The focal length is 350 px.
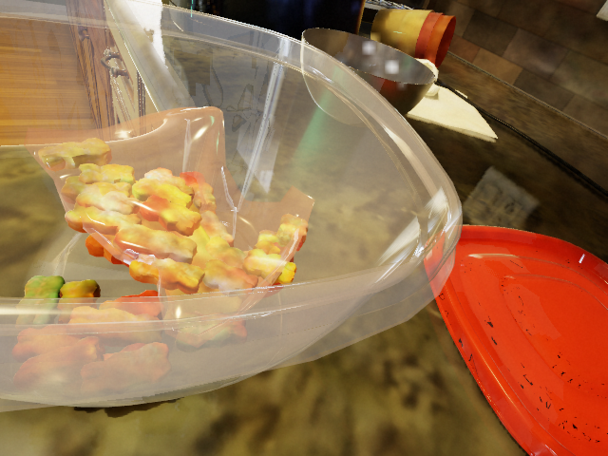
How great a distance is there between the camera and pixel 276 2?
0.40 meters

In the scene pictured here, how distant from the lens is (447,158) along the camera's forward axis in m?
0.34

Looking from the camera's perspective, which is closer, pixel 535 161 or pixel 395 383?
pixel 395 383

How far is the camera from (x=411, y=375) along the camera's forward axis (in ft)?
0.50

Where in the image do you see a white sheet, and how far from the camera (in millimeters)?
(446, 103), 465 millimeters

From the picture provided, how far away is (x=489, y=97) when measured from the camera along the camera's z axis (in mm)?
554

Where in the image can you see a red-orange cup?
(437, 35)

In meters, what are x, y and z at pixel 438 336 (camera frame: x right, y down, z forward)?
(0.066, 0.053, 0.173)

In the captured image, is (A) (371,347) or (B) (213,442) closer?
(B) (213,442)

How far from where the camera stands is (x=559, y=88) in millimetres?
594

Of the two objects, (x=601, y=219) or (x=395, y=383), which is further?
(x=601, y=219)

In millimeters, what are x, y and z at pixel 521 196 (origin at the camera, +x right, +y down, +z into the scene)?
(195, -29, 316)

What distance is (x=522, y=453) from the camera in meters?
0.14

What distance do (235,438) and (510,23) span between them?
0.79m

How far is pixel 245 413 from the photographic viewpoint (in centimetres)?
12.5

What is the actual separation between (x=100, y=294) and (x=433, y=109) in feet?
1.36

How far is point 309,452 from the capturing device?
121 mm

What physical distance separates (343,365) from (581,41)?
2.254 ft
